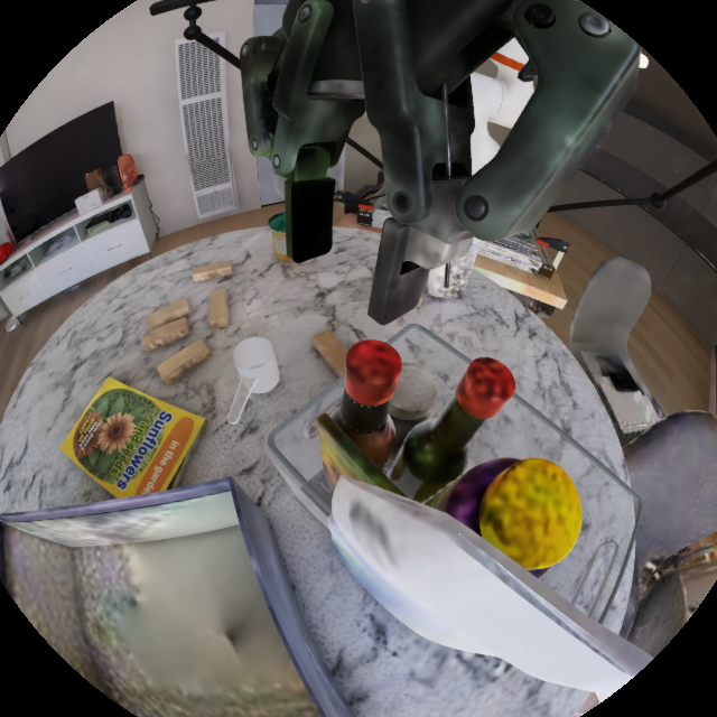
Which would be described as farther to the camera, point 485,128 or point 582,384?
point 485,128

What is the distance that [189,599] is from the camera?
0.548ft

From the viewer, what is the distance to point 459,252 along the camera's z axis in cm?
7.2

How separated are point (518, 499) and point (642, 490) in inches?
28.79

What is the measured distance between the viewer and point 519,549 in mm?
91

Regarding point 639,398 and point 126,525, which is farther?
point 639,398

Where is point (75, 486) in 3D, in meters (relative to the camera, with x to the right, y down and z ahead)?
(-0.345, 0.156, 0.208)

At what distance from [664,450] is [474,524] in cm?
66.6

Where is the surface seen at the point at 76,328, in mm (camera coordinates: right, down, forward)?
(-538, -57, 367)

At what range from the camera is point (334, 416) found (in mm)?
178

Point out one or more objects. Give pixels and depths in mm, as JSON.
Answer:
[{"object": "white scoop", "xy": [253, 373], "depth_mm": 289}, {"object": "wooden block", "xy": [166, 337], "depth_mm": 352}, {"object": "yellow book", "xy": [140, 454], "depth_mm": 241}, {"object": "bottle", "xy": [433, 447], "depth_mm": 168}]

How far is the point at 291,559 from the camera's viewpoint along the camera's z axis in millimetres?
212

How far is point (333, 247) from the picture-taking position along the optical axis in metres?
0.540

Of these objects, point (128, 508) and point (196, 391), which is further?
point (196, 391)

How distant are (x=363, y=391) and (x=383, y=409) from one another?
2.5cm

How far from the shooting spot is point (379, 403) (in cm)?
13.7

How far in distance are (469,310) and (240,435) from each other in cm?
38.0

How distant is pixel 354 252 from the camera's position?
530 mm
